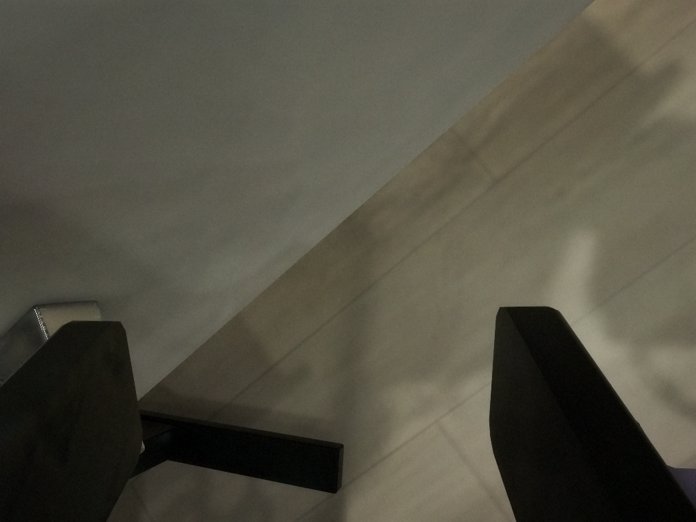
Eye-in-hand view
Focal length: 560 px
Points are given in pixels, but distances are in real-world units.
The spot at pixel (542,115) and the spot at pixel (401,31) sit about 79.9 cm from each other.
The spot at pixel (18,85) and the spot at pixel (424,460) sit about 90.0 cm from each other.
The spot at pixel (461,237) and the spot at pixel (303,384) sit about 36.1 cm from each other.
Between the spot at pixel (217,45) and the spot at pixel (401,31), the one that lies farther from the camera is the spot at pixel (401,31).
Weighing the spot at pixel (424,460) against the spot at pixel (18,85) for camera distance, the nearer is the spot at pixel (18,85).
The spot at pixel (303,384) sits 95.4 cm from the camera.
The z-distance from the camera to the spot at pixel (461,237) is 86.7 cm.
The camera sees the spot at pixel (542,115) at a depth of 82.9 cm.
